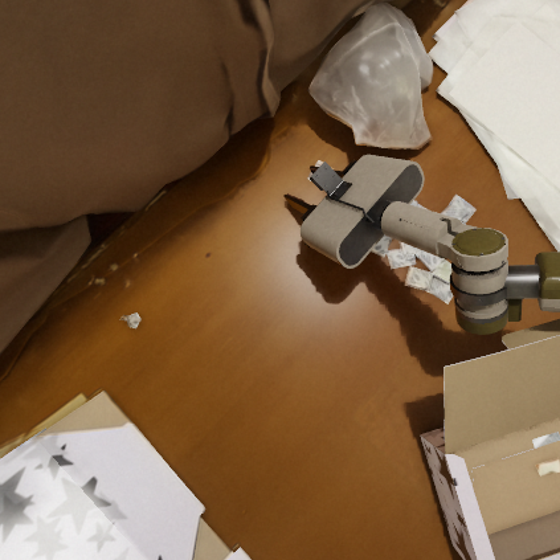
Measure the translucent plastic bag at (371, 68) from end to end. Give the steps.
Physical span ≈ 18.1 cm
Edge pixels: (341, 38), (427, 124)
Apparent span = sqrt((427 - 341)^2 + (124 - 38)^2) = 122 px
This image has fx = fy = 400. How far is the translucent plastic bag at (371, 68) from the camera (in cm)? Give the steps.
Distance = focal length * physical span / apparent span = 400 * 18.1 / 122 = 59.3 cm
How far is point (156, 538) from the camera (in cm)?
51.7
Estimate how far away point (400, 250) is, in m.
0.61
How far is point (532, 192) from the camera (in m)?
0.63
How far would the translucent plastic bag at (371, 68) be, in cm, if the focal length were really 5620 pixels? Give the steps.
Distance = focal length * physical span / apparent span = 5620 * 18.1 / 122 = 833.8 cm
